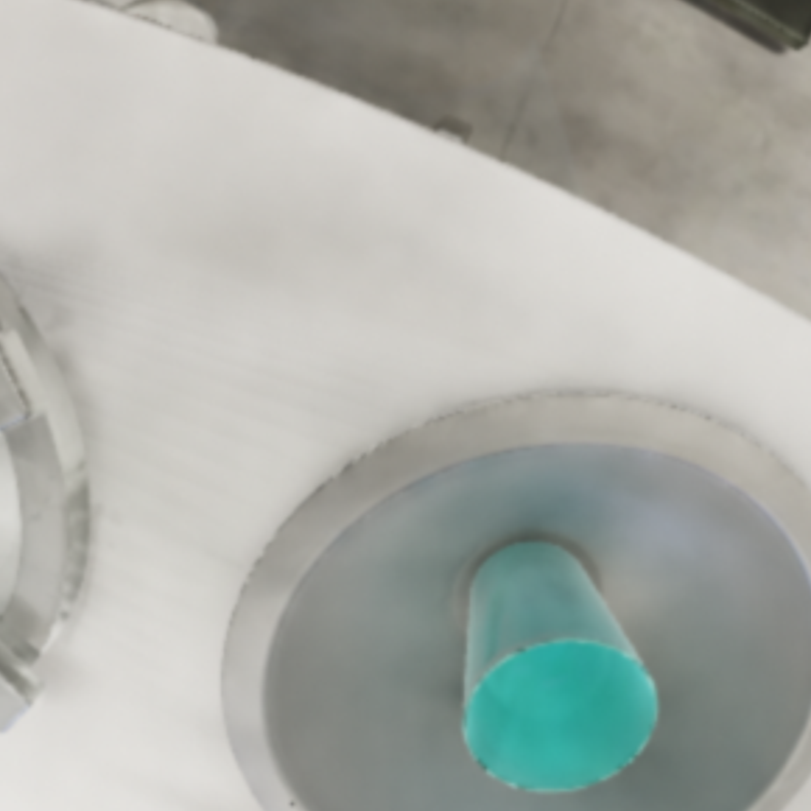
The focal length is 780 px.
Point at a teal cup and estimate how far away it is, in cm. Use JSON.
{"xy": [529, 669], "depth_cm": 23.1}
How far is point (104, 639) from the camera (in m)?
0.17
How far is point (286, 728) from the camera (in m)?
0.19
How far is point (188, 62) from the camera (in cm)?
14.3
